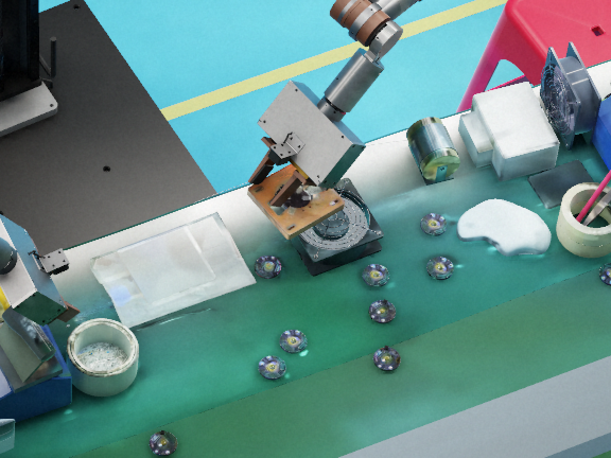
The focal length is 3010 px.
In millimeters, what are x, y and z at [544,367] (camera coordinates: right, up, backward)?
(352, -204, -4430)

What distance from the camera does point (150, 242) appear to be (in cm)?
451.2

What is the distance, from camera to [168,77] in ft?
18.152

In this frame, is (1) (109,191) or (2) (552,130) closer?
(2) (552,130)

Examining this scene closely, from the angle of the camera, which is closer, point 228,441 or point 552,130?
point 228,441

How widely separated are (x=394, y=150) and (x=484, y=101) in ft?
0.518

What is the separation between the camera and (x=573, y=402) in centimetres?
299.8

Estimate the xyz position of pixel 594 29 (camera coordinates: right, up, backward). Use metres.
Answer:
(0.488, 0.338, -5.088)

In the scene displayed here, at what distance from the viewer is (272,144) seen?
4414 millimetres

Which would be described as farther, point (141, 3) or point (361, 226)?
point (141, 3)

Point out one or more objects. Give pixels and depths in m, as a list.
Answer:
- round open container [112,353]: 4.382 m
- white box [524,135]: 4.602 m
- white curved slab [503,227]: 4.550 m
- white rectangular sheet [177,262]: 4.494 m

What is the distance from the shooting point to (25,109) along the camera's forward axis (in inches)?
195.87

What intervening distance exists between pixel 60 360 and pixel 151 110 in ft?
2.684

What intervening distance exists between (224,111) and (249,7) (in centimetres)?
25.3

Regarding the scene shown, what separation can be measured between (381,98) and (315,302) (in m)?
1.130

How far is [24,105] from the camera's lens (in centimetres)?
498.0

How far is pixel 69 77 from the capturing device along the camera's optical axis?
16.533 feet

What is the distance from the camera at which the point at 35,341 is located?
4217mm
